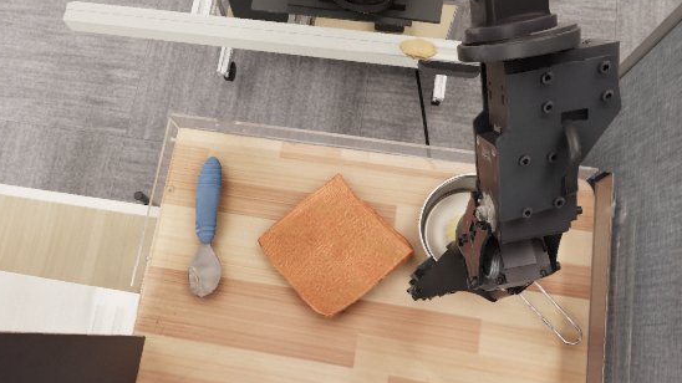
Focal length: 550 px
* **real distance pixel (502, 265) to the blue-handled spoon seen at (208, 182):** 29.7cm
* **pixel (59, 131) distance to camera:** 116.9cm
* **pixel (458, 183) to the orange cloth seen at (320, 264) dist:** 14.0cm
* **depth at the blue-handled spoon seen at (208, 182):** 49.4cm
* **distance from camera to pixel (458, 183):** 48.7cm
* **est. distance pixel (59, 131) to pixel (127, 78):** 18.8cm
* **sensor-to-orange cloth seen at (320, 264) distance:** 47.8cm
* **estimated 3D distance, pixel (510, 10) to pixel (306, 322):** 32.5cm
